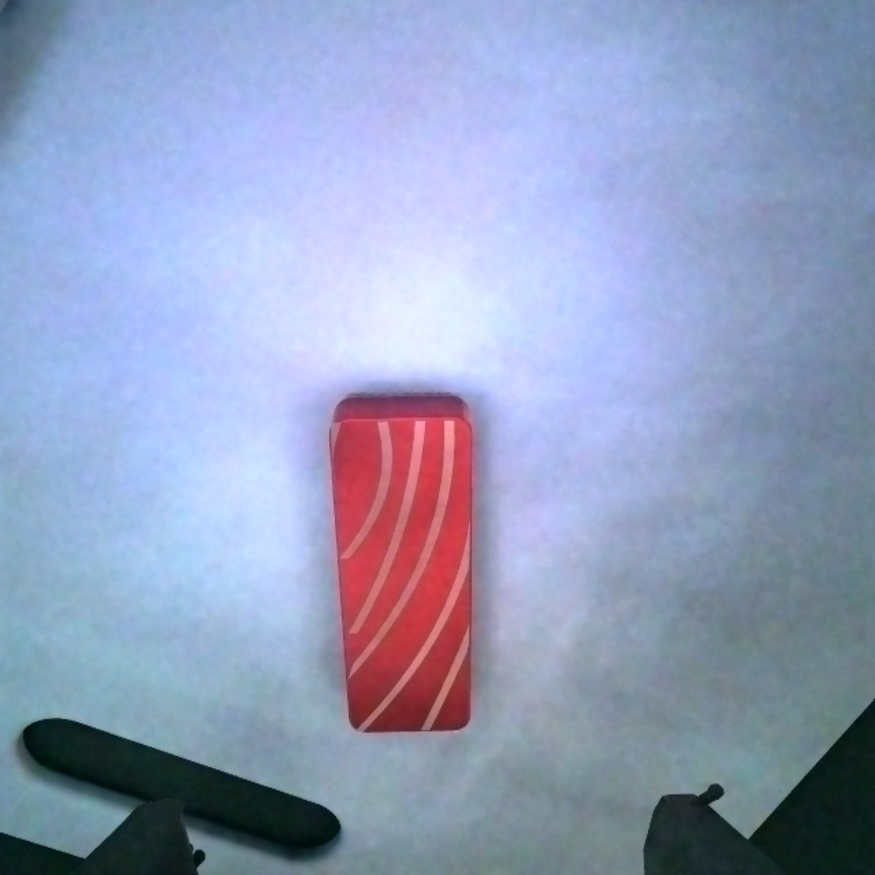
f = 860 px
Q: To grasp the toy salmon slice, what opening width is needed?
A: 1.0 inches
Q: What's the camera's distance to the toy salmon slice?
A: 6.3 inches
